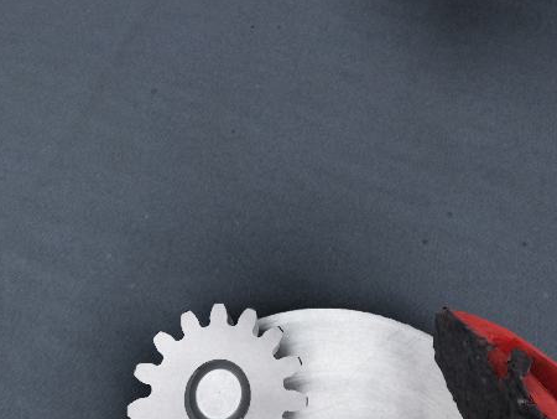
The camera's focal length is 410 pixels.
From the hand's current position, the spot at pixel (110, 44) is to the left.
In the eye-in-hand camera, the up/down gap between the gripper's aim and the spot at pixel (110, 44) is 6.2 cm up.
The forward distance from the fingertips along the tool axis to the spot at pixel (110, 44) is 13.5 cm.
